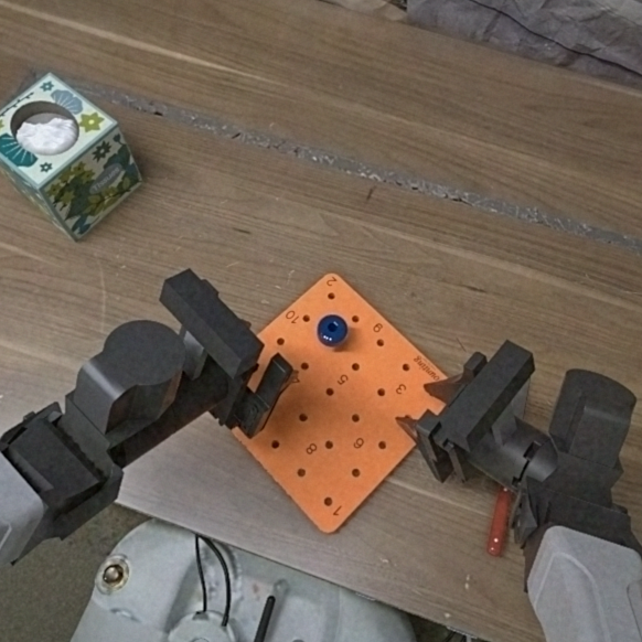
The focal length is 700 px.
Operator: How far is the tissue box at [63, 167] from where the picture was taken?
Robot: 74.0 cm
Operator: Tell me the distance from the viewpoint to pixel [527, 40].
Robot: 93.1 cm
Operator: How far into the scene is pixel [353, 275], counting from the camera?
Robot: 83.5 cm
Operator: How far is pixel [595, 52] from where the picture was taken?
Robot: 91.1 cm
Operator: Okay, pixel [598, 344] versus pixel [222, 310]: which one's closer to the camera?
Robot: pixel [222, 310]
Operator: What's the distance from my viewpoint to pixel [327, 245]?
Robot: 84.9 cm
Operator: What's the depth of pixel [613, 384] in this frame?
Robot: 56.7 cm
